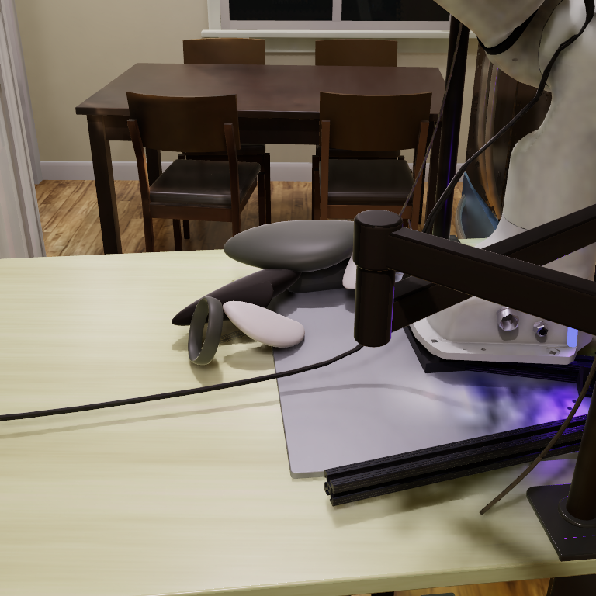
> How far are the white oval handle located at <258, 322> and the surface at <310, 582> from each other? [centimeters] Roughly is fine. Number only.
35
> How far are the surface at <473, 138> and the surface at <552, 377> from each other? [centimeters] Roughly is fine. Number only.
146
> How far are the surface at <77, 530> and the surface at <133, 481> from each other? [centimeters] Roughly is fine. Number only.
7
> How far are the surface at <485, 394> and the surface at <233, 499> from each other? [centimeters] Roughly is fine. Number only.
31
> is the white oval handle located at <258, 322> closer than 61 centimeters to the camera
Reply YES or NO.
NO.
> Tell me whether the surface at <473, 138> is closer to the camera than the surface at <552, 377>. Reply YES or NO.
NO.
